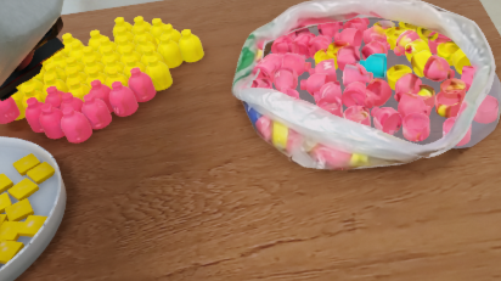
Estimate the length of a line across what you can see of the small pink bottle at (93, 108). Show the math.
Real size ≈ 4.1 cm
Endpoints: (85, 95), (105, 126)
Size in pixels = √((105 - 85)² + (126 - 95)²) = 37 px
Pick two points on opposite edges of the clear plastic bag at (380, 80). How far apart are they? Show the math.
Real size ≈ 28.7 cm
Endpoints: (232, 92), (494, 71)
Size in pixels = √((494 - 232)² + (92 - 71)²) = 263 px
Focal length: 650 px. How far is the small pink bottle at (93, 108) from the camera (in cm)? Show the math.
Depth = focal length · real size / size in pixels = 650 · 4.1 / 37 = 72.0 cm
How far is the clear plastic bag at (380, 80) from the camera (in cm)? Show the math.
Depth = focal length · real size / size in pixels = 650 · 28.7 / 263 = 70.9 cm
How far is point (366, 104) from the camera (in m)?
0.706
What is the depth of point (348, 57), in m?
0.762
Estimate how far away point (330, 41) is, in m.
0.795
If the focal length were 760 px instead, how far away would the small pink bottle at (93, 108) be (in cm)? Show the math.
Depth = focal length · real size / size in pixels = 760 · 4.1 / 37 = 84.2 cm
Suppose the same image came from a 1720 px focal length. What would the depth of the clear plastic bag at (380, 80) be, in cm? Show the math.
Depth = focal length · real size / size in pixels = 1720 · 28.7 / 263 = 187.7 cm
